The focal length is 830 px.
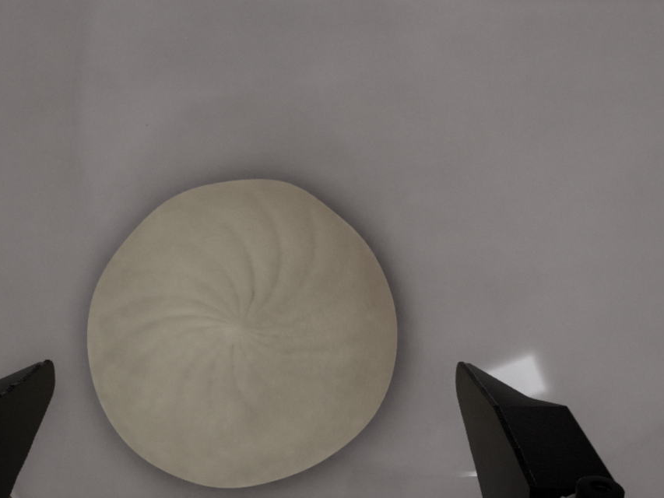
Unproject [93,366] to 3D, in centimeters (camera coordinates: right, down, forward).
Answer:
(-5.6, 2.8, 19.5)

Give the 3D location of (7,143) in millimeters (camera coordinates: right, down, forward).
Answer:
(-88, -29, 223)

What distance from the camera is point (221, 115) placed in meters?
0.23

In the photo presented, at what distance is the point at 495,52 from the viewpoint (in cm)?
23.5

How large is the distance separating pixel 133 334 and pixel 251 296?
29 millimetres

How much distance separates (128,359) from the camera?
0.18m

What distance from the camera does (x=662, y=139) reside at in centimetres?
23.6

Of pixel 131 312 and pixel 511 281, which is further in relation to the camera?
pixel 511 281

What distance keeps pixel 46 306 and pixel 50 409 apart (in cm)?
2.7

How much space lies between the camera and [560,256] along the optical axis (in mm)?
233

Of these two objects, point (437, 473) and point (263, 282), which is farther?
point (437, 473)

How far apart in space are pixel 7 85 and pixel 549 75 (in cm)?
15.0

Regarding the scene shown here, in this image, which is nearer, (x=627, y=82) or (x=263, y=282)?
(x=263, y=282)

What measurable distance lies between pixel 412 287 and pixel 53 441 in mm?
103

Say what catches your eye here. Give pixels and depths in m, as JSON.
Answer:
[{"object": "white steamed baozi", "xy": [216, 387], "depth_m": 0.177}]

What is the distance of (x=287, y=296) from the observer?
180 mm

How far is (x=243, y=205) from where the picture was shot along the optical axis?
19.1cm

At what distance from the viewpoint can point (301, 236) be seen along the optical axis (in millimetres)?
190
